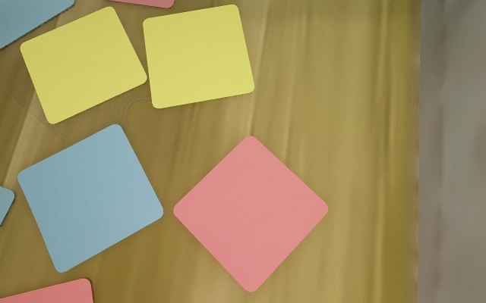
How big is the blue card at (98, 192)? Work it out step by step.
True size ≈ 7.8 cm
Edge pixels: (37, 224), (143, 170)
Size in pixels = sqrt((143 - 37)^2 + (224 - 170)^2) = 119 px
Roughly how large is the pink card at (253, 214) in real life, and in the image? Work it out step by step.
True size ≈ 7.5 cm
Edge pixels: (210, 171), (291, 252)
Size in pixels = sqrt((291 - 210)^2 + (252 - 171)^2) = 115 px
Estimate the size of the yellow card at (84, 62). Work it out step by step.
True size ≈ 7.8 cm
Edge pixels: (34, 85), (130, 42)
Size in pixels = sqrt((130 - 34)^2 + (85 - 42)^2) = 105 px
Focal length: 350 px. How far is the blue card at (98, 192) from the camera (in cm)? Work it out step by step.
Distance from the camera = focal length * true size / size in pixels = 350 * 7.8 / 119 = 22.9 cm
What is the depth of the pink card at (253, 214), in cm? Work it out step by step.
Distance from the camera = focal length * true size / size in pixels = 350 * 7.5 / 115 = 22.8 cm
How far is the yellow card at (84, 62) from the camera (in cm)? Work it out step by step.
Distance from the camera = focal length * true size / size in pixels = 350 * 7.8 / 105 = 26.0 cm
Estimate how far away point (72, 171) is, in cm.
24.1
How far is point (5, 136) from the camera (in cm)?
25.2
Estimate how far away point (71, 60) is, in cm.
26.6
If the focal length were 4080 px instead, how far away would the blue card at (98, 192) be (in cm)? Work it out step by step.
Distance from the camera = focal length * true size / size in pixels = 4080 * 7.8 / 119 = 267.4 cm
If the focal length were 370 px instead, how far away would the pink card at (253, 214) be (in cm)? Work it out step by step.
Distance from the camera = focal length * true size / size in pixels = 370 * 7.5 / 115 = 24.1 cm
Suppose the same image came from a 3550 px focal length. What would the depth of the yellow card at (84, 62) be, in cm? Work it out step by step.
Distance from the camera = focal length * true size / size in pixels = 3550 * 7.8 / 105 = 263.7 cm
